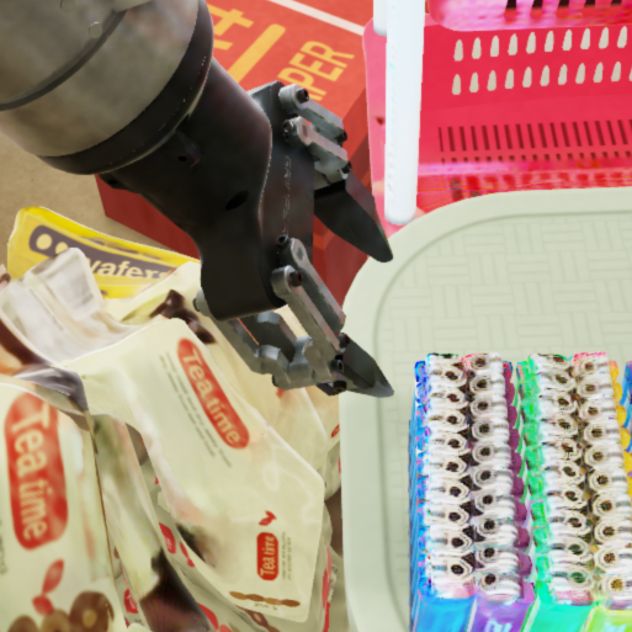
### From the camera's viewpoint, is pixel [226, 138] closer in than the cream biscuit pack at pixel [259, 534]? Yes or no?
Yes

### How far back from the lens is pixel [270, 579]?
77.5 centimeters

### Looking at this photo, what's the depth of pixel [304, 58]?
116.5 centimeters

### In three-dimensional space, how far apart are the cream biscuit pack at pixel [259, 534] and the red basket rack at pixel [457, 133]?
44.8 centimeters

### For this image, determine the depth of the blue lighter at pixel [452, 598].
45.0 centimeters

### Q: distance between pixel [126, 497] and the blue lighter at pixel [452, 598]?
38.7 centimeters

